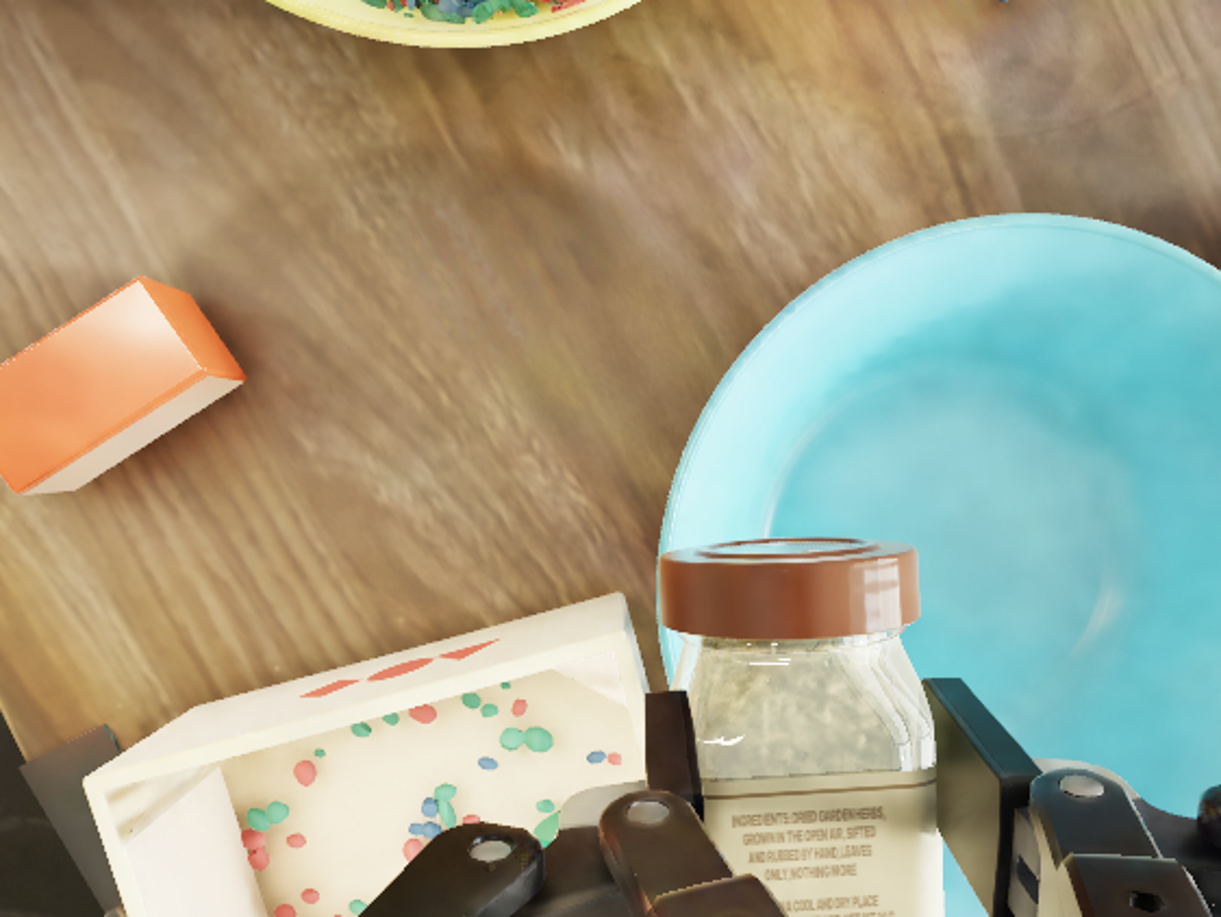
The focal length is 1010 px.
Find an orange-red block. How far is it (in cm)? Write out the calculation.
Pixel: (120, 381)
Edges: (59, 326), (138, 449)
Apparent size = √((138 − 59)² + (449 − 326)²) = 146 px
True size ≈ 4.0 cm
Depth = focal length × true size / apparent size = 1010 × 4.0 / 146 = 27.7 cm
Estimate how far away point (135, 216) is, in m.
0.29
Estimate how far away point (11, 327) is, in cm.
28.6
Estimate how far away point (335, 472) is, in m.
0.30
